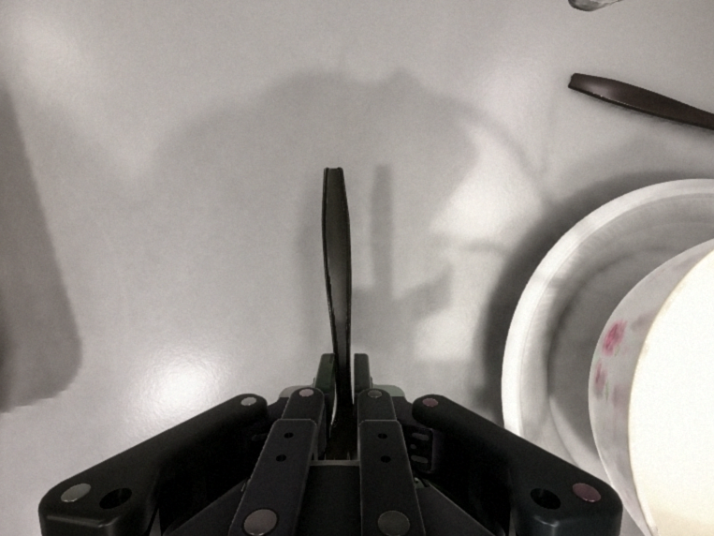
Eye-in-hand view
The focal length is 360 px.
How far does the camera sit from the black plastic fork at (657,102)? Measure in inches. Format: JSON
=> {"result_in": 8.5}
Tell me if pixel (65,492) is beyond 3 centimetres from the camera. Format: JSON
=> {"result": true}
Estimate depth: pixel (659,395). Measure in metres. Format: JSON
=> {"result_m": 0.202}
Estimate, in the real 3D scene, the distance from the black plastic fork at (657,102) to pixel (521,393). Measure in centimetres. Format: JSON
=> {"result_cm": 19.1}
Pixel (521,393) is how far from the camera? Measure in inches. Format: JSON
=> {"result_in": 7.4}
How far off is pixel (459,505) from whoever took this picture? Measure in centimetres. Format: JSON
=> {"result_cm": 10.7}
